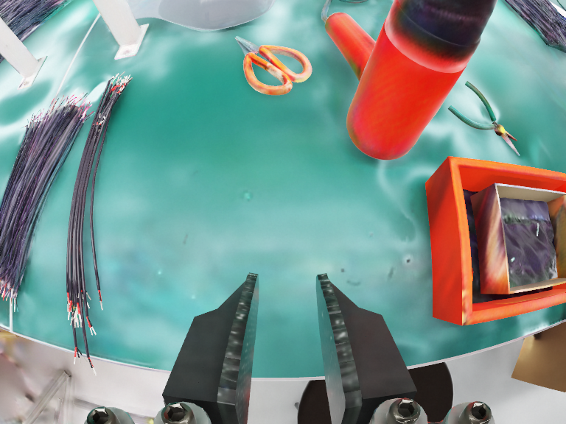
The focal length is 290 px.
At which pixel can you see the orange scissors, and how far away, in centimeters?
(277,71), 27.8 centimeters

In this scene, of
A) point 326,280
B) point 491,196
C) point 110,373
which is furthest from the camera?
point 110,373

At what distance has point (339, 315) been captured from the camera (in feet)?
0.215

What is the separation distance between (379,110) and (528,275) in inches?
8.38

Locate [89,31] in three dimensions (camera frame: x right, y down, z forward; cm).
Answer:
(-32.2, -30.1, 33.1)

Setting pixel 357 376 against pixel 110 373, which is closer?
pixel 357 376

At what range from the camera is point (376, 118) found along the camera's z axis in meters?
0.206

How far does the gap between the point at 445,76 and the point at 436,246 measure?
0.473ft

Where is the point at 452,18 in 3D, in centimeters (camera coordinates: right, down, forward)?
(8.7, -10.0, 10.5)

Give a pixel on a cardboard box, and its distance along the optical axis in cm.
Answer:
(485,205), 20.7 cm

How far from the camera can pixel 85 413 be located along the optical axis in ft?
2.582

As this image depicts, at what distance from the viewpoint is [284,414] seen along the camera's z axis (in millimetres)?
823

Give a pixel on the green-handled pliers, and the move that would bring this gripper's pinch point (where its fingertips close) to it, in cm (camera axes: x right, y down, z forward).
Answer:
[479,126], offset (22.5, -12.5, 16.2)

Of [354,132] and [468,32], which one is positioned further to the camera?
[354,132]

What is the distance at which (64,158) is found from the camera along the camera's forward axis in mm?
261

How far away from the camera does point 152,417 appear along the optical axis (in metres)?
0.785

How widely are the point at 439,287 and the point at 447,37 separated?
18.9 cm

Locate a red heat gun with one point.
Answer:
[390,93]

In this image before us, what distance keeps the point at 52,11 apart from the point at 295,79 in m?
0.594

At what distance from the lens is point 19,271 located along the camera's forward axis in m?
0.223

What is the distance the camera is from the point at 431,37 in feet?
0.397

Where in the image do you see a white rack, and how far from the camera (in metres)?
[20, 62], 0.275 metres
